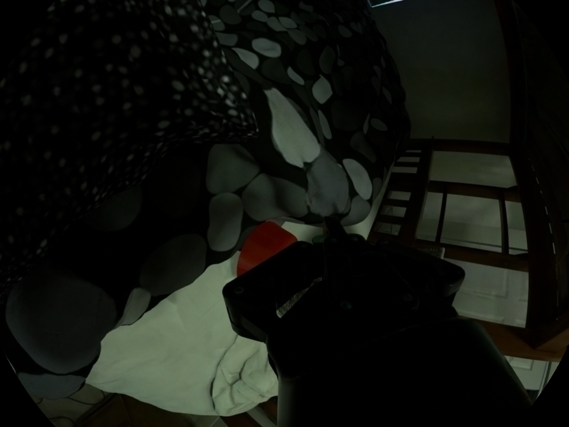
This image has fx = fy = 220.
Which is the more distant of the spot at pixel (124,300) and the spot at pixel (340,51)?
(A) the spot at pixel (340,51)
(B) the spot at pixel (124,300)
A
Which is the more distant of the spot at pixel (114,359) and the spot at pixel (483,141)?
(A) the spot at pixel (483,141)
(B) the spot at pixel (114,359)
A
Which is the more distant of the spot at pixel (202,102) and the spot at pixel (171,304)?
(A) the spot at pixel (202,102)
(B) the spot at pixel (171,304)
B
